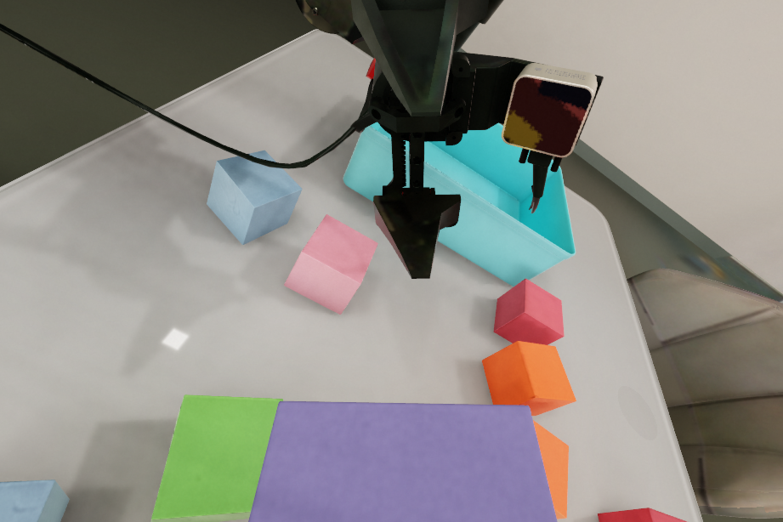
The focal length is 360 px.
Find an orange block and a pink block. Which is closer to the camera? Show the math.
Orange block: pixel (546, 381), depth ~ 36.8 cm
Pink block: pixel (340, 264), depth ~ 33.2 cm
Depths: 33.2 < 36.8
Closer: pink block
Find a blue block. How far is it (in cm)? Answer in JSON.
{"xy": [235, 198], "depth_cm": 34.0}
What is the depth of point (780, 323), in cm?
66.9
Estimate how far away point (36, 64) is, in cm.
127.0
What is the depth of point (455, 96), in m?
0.219
